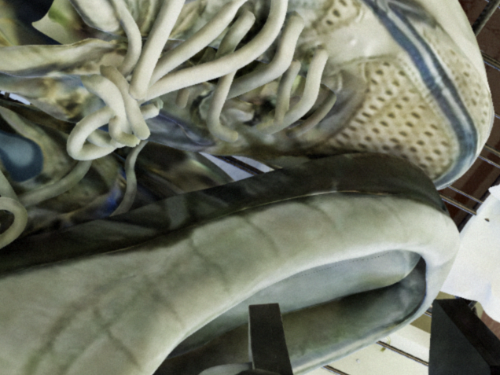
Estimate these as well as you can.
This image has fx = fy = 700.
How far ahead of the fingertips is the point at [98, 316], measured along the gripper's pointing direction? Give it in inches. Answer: 2.1 inches
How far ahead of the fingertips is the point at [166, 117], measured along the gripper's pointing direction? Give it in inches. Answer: 4.0 inches
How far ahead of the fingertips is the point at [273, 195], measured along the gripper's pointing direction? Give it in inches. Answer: 3.0 inches
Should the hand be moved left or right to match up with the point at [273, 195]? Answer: Left
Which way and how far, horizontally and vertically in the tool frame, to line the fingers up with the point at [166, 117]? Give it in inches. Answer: Left 2.0 inches; up 1.6 inches
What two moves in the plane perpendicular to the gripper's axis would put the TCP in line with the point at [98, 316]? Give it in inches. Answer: Left 2.8 inches; down 0.7 inches
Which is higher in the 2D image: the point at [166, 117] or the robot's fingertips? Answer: The point at [166, 117]
